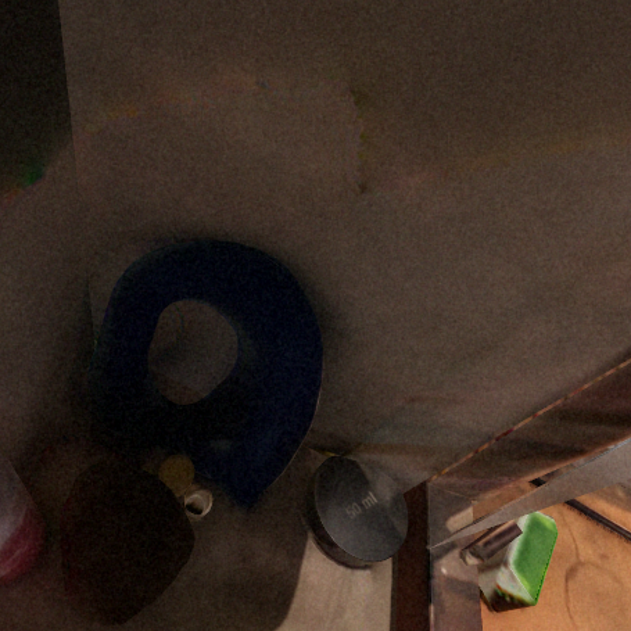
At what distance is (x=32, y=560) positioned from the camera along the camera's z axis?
235 mm

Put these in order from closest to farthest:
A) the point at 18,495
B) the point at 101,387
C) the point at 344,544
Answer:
the point at 18,495, the point at 101,387, the point at 344,544

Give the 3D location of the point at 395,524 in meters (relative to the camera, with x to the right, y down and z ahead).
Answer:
(0.056, 0.153, 0.327)

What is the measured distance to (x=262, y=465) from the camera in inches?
11.79

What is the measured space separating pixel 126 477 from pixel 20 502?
2.53 inches

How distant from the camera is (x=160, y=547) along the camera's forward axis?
0.756 feet

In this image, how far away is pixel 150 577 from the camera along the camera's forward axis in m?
0.223

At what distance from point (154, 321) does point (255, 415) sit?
92 millimetres

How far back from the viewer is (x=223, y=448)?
0.294 meters

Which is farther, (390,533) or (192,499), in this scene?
(390,533)

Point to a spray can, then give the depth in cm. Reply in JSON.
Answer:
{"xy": [14, 536], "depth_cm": 18.9}

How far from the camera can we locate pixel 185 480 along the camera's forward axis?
290 mm

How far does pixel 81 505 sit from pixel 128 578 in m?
0.048

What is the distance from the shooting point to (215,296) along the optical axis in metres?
0.226

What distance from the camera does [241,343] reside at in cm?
24.2

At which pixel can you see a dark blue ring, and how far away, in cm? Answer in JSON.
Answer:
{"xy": [225, 451], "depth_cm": 29.5}

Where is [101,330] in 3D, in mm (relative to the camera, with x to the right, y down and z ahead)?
(-146, 12, 252)

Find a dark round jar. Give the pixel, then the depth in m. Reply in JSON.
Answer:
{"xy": [364, 519], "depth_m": 0.320}

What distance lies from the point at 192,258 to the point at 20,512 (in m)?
0.156

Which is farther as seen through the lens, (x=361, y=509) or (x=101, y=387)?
(x=361, y=509)

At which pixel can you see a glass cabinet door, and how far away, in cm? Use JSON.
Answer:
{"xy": [488, 548], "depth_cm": 30.4}
